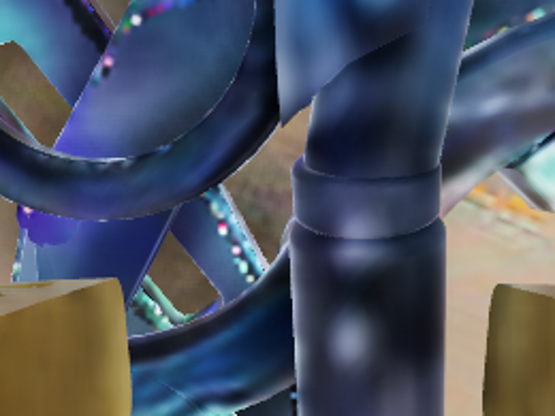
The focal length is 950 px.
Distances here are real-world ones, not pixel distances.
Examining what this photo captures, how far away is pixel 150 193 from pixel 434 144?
30 mm

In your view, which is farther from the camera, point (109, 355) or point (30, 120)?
point (30, 120)

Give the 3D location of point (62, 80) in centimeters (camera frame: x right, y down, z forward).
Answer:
(-2.6, -1.5, 11.5)

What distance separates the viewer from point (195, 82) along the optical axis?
110 mm

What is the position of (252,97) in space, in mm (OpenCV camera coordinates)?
(-2, -11, 96)

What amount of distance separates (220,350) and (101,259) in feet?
0.062

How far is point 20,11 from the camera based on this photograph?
0.112 m

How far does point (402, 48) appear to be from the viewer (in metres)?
0.083

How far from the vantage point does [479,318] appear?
0.142 metres

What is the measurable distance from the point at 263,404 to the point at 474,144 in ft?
0.166

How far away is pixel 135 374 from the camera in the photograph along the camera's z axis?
0.116 metres

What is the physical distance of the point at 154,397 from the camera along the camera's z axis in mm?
117

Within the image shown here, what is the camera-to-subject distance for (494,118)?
99 mm

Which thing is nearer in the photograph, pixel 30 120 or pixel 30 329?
pixel 30 329

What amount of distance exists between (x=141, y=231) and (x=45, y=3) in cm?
2.9

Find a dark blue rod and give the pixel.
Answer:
(363, 402)

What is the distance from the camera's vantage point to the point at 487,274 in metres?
0.139

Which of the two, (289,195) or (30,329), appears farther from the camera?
(289,195)
